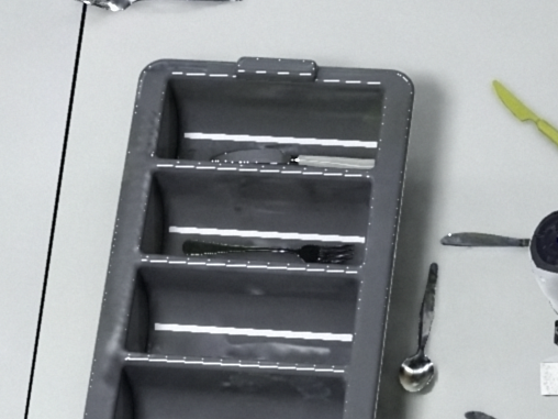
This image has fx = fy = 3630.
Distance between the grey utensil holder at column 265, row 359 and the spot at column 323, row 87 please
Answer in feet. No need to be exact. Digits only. 1
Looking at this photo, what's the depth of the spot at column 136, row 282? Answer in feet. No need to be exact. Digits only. 13
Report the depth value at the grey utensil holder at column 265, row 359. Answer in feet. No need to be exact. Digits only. 14
